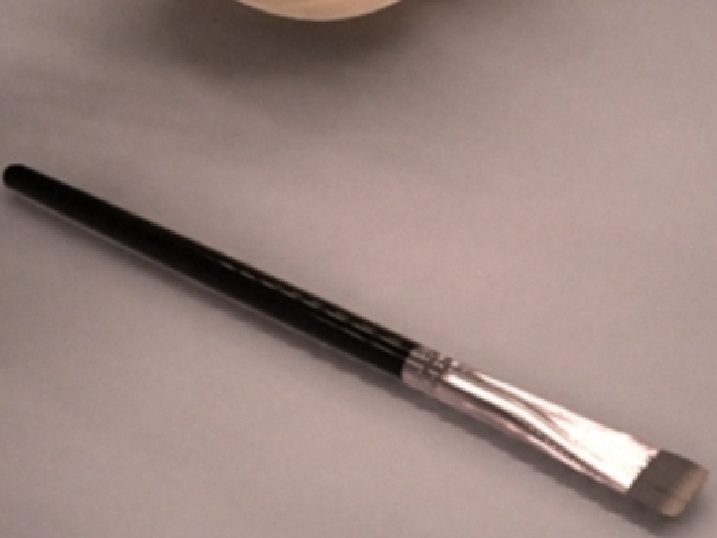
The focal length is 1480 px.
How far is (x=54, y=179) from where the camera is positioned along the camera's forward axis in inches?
10.97

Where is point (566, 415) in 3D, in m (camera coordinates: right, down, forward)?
(0.031, 0.022, 0.217)

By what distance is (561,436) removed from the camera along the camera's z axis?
0.214 metres

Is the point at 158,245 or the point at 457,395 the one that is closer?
the point at 457,395

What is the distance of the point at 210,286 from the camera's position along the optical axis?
0.829 ft

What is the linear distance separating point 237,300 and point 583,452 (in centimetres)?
6.8

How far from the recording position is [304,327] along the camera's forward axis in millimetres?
240

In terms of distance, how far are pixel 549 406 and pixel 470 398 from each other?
1.2 cm

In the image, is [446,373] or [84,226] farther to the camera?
[84,226]

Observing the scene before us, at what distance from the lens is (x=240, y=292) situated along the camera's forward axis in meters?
0.248

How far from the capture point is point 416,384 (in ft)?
0.749

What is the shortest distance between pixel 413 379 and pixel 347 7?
11.4cm

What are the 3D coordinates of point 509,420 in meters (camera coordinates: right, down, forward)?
(0.022, 0.022, 0.218)

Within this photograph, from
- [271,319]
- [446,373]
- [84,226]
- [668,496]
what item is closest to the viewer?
[668,496]

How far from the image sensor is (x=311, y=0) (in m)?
0.316

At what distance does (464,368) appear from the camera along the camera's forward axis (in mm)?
225
